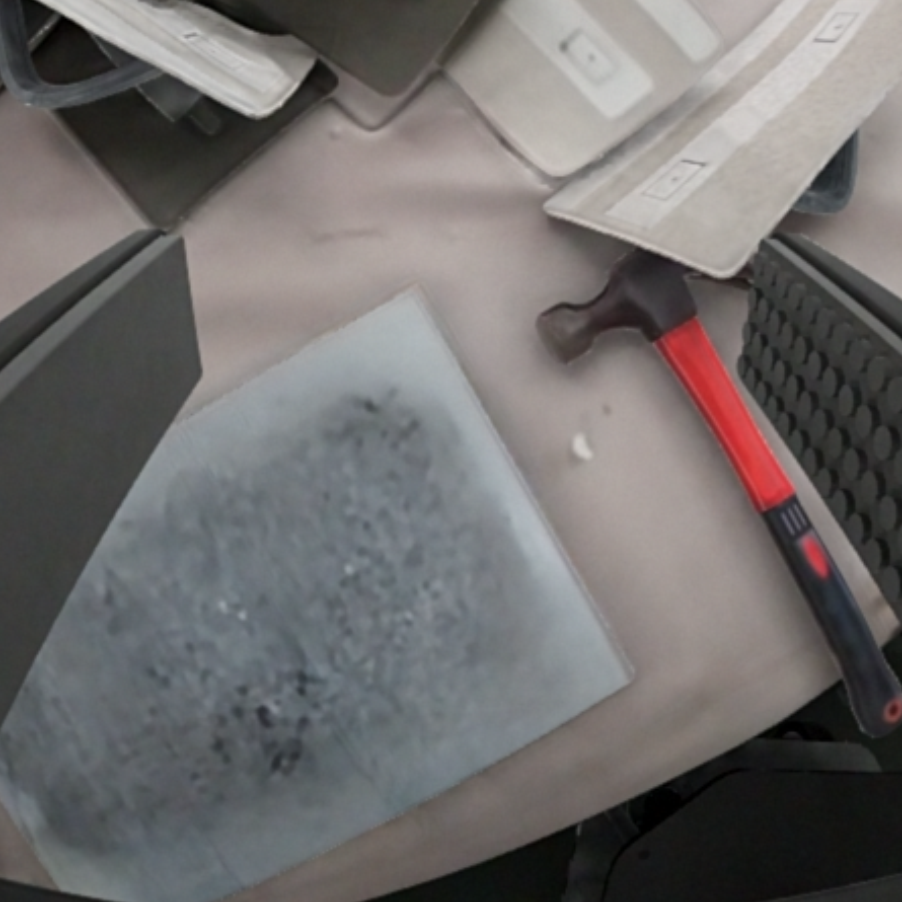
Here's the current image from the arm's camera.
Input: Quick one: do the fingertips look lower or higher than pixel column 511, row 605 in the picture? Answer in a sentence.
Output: In the picture, the fingertips appear higher than pixel column 511, row 605.
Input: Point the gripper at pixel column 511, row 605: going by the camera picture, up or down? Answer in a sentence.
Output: Head down to aim at pixel column 511, row 605.
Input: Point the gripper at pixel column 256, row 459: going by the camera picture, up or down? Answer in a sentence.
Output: Head down to aim at pixel column 256, row 459.
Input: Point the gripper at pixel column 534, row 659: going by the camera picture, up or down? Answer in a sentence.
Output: Head down to aim at pixel column 534, row 659.
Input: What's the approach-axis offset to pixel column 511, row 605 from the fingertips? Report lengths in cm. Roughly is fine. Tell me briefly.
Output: About 14cm.
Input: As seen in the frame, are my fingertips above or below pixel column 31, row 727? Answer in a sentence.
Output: In the frame, the fingertips are above pixel column 31, row 727.
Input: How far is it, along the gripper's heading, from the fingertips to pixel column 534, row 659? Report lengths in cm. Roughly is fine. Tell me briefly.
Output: Roughly 13cm.
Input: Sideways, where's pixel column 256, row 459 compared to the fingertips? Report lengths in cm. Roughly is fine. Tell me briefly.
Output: 9cm left, approximately.
